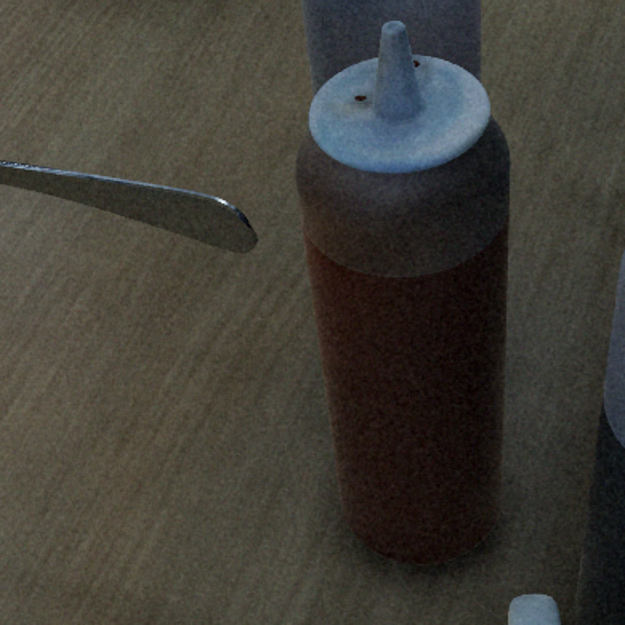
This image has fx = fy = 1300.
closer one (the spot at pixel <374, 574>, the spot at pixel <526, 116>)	spot at pixel <374, 574>
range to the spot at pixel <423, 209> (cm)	27.4
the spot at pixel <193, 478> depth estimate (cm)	40.7
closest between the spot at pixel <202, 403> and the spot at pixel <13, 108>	spot at pixel <202, 403>
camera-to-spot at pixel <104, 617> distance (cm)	37.6
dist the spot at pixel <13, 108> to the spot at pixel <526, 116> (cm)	21.2
